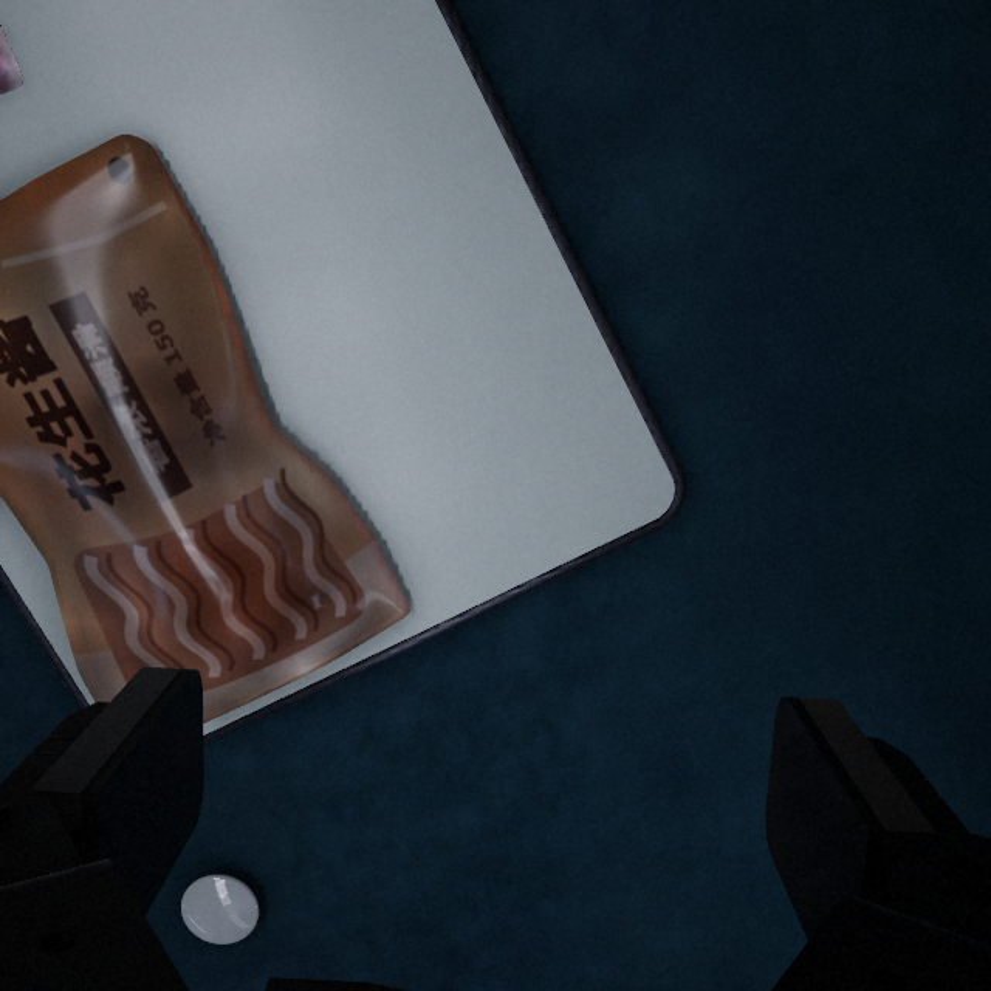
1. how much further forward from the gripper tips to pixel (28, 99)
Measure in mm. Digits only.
222
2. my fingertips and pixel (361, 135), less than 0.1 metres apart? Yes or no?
no
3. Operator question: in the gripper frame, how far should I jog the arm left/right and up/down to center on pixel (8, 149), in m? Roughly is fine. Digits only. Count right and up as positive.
-0.16, 0.10
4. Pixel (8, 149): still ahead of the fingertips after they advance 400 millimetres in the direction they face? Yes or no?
no
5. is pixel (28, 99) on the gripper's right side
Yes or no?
no
